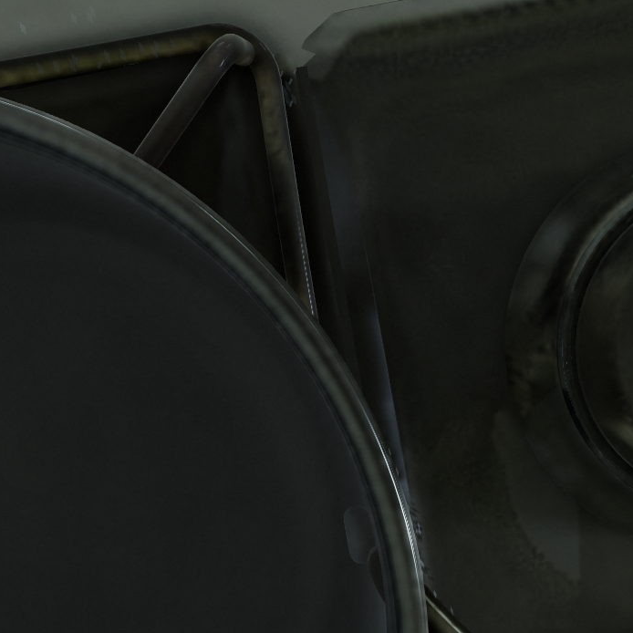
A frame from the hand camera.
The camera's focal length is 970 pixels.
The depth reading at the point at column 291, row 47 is two hundred seventy-nine millimetres.
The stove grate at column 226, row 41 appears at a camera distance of two hundred thirty-nine millimetres.
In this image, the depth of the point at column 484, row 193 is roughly two hundred ninety-three millimetres.
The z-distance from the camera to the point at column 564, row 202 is two hundred ninety-four millimetres.
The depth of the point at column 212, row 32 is two hundred sixty-six millimetres.
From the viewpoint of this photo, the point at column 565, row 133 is two hundred ninety-four millimetres away.
